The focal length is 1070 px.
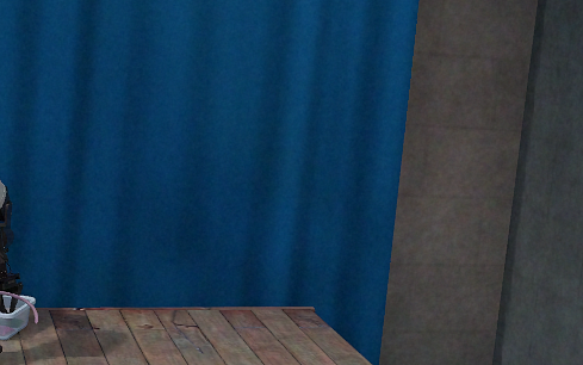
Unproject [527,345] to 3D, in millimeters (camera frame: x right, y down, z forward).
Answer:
(671, 462, 3024)

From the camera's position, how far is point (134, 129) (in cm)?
259.6

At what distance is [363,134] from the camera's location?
277.4 centimetres

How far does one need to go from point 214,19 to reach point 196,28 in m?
0.053

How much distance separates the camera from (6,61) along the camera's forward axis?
2468mm

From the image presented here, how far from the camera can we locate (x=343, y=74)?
2.719 meters

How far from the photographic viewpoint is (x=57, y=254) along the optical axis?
8.479ft

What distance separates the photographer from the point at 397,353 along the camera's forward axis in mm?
3115

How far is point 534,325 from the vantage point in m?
2.991

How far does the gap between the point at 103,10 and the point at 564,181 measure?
4.232 ft

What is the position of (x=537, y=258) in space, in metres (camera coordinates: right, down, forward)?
(0.691, 0.213, 2.991)

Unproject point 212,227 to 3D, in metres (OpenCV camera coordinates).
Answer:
(-0.197, 0.112, 2.709)

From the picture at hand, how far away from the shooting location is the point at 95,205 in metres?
2.603

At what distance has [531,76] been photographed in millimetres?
3058
